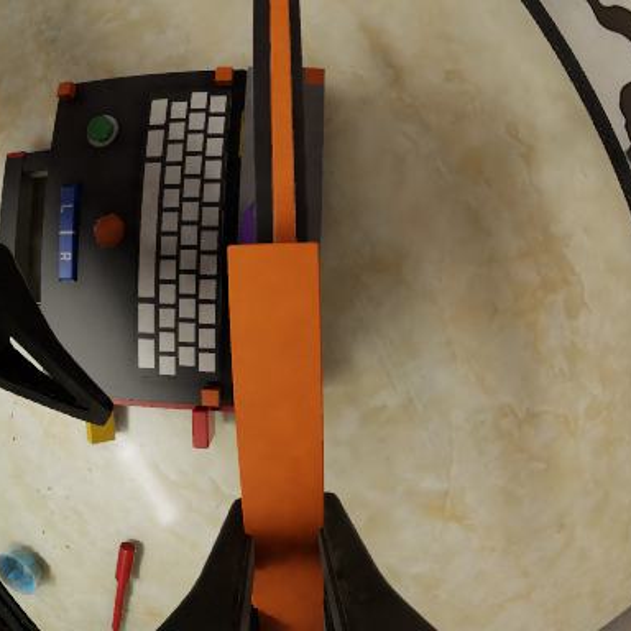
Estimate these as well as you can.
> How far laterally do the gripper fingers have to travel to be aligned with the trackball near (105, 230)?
The left-right offset of the trackball near (105, 230) with respect to the end effector is 103 millimeters to the left.
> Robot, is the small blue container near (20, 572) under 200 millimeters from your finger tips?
No.
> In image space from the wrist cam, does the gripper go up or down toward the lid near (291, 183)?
To face the lid near (291, 183) head-on, the arm should shift in its camera frame up.
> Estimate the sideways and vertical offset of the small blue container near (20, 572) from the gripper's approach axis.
The in-plane displacement from the gripper axis to the small blue container near (20, 572) amounts to 261 millimeters to the left and 271 millimeters down.
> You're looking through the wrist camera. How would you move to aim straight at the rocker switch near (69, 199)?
The in-plane displacement between the gripper axis and the rocker switch near (69, 199) amounts to 129 millimeters to the left and 48 millimeters up.
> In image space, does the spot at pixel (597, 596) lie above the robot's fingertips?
No.
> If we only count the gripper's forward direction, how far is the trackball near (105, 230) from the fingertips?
Along where the gripper points, the separation between its tips and the trackball near (105, 230) is 174 millimeters.
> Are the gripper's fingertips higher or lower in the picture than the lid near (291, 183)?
The gripper's fingertips are lower in the picture.
